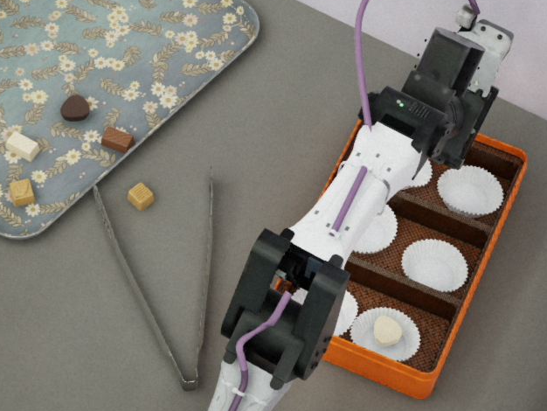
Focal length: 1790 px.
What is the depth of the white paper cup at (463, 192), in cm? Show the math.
Actual span ≈ 7.0 cm
Edge pixels: (442, 199), (499, 182)
Span in pixels = √((499 − 442)² + (199 − 182)²) = 59 px
Depth = focal length × actual span / span in pixels = 1790 × 7.0 / 59 = 212.4 cm
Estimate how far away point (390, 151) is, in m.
1.73
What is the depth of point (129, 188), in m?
2.10
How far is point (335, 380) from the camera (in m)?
1.97
